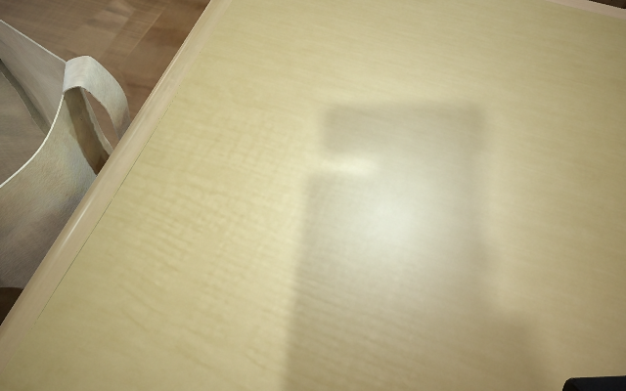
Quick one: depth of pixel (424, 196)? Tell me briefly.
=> It's roughly 32.3 cm from the lens.
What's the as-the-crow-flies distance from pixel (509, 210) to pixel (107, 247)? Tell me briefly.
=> Somewhere around 24.5 cm.
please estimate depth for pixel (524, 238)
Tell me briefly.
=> Maybe 31.0 cm.
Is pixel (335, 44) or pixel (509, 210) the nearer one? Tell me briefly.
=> The closer one is pixel (509, 210).
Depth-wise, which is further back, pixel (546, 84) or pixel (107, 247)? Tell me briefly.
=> Pixel (546, 84) is the more distant one.
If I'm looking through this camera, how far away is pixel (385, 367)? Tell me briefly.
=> 27.3 cm or so.
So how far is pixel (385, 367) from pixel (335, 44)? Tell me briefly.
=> They're about 23.4 cm apart.
